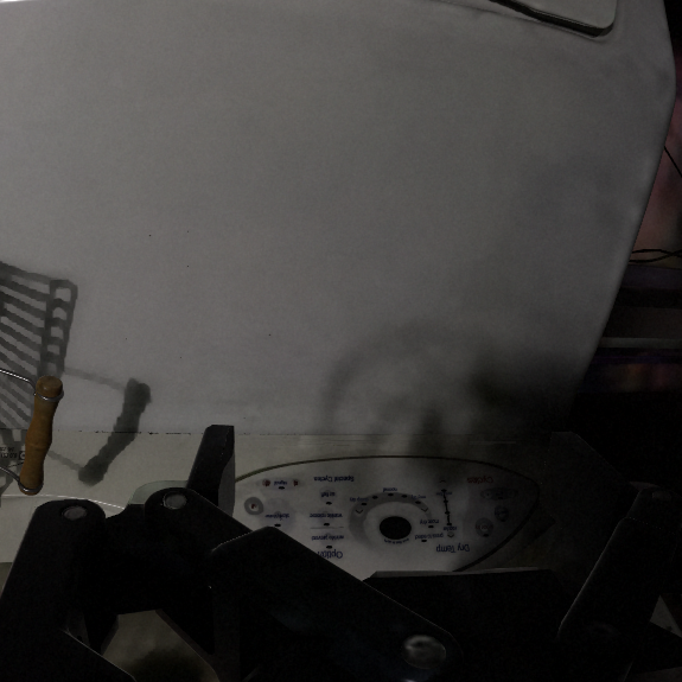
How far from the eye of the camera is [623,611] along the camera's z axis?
0.08 meters

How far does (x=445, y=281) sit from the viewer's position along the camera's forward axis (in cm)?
57.5

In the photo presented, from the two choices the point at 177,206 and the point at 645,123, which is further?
the point at 645,123

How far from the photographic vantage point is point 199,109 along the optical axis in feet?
1.48

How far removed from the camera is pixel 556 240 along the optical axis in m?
0.57

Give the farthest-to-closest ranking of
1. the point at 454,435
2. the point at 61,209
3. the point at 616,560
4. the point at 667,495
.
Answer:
the point at 454,435, the point at 61,209, the point at 667,495, the point at 616,560

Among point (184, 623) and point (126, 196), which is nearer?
point (184, 623)

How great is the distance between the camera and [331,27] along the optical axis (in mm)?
435

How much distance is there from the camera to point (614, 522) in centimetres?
12.6

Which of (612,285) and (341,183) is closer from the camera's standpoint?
(341,183)

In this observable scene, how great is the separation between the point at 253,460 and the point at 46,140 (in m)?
0.36

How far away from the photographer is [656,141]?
21.10 inches

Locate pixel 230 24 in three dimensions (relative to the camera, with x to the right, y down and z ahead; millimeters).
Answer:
(-79, -240, 420)

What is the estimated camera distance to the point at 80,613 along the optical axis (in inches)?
3.28

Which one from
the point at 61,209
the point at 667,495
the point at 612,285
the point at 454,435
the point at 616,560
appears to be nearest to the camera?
the point at 616,560

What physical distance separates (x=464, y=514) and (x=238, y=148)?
1.382 ft

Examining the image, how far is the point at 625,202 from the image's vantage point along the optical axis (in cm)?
56.6

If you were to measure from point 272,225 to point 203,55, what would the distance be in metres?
0.15

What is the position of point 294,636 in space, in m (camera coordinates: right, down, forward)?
(-0.006, 0.043, 0.082)

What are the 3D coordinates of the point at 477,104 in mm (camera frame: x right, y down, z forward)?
(118, -200, 491)

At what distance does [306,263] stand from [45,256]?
0.748ft

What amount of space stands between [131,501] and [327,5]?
1.398ft

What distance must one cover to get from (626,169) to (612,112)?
6.2 cm
